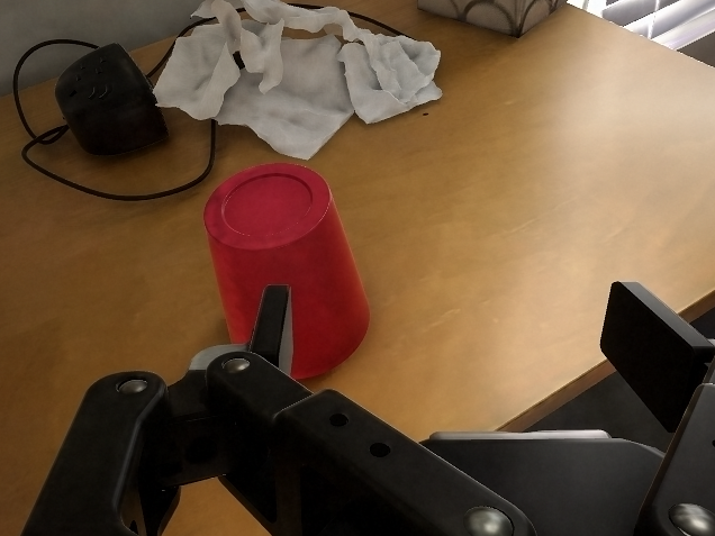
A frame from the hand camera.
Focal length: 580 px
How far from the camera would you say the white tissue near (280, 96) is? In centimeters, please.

43.6 centimeters

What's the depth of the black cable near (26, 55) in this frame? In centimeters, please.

47.3 centimeters

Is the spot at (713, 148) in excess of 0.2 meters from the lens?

yes

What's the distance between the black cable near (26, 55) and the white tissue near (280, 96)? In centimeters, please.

22.5 centimeters

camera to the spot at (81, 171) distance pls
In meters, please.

0.421 meters

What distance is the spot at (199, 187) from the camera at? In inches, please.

15.6 inches

